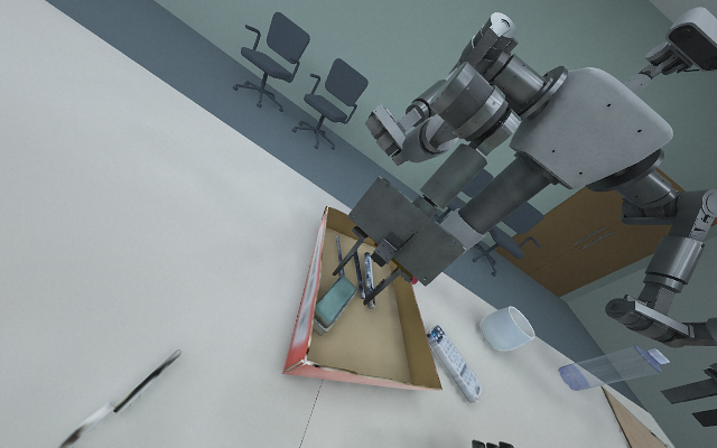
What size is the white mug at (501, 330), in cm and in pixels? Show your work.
Physical span ≈ 12.7 cm
Opposite edges: (484, 339), (526, 319)
Apparent span = √((526 - 484)² + (339 - 319)²) = 47 px
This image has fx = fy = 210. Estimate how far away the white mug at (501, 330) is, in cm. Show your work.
Depth = focal length × physical span / apparent span = 210 × 12.7 / 47 = 56.7 cm
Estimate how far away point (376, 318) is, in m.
0.435
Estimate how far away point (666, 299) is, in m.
0.589
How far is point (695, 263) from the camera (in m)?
0.580
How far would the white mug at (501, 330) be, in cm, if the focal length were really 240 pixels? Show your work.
Depth = focal length × physical span / apparent span = 240 × 12.7 / 47 = 64.9 cm
